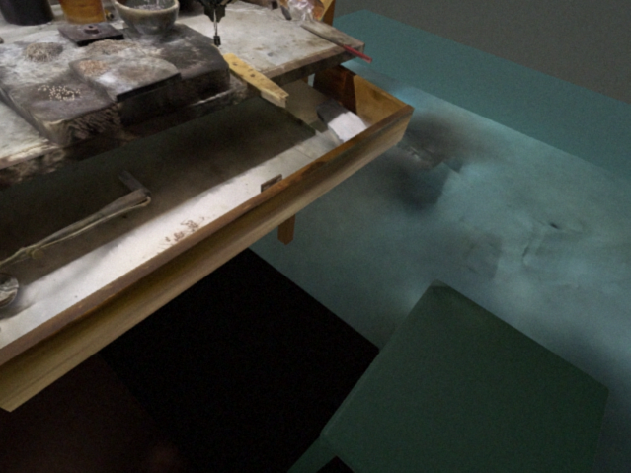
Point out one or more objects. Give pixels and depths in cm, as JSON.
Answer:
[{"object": "ceramic bowl", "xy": [163, 21], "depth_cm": 54.8}, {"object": "flat grey slab", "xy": [126, 74], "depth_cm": 46.1}, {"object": "red handled file", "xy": [349, 48], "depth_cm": 69.8}]

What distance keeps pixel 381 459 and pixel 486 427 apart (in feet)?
0.594

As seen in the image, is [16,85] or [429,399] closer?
[16,85]

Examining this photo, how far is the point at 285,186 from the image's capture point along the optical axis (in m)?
0.502

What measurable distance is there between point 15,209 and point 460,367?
73.0 centimetres

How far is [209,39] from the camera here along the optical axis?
59.2 centimetres

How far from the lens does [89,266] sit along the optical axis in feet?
1.489

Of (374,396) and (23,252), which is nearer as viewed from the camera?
(23,252)

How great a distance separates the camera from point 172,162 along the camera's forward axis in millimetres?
595

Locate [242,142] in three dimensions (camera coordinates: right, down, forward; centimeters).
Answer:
(-13.5, -17.4, 65.8)

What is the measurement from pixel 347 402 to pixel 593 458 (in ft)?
1.272

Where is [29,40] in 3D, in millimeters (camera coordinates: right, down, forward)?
(-408, -279, 507)

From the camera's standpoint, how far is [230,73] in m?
0.585

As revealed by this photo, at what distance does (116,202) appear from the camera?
0.485m

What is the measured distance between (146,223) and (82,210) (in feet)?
0.297

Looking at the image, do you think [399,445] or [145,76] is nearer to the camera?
[145,76]

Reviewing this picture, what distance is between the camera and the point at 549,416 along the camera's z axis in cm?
58.5

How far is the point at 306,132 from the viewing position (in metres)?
0.711
